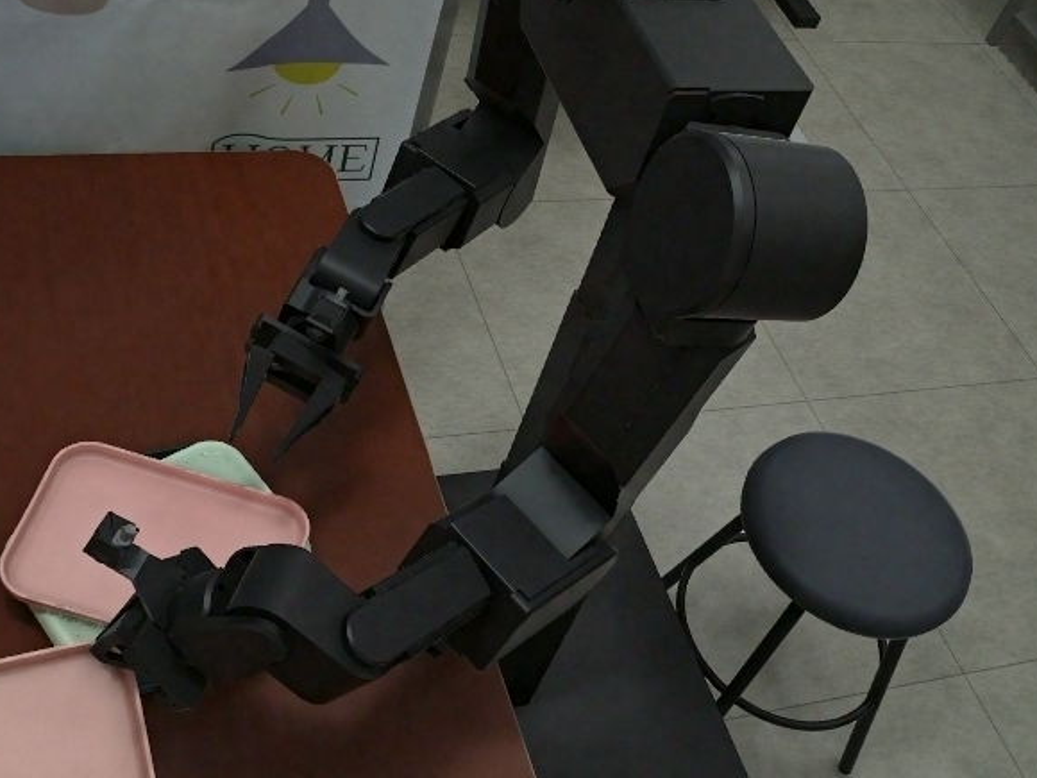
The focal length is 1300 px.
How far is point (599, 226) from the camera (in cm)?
278.6
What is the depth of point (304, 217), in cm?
150.2
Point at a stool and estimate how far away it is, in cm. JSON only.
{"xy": [839, 566], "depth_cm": 168.4}
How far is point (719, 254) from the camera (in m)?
0.798
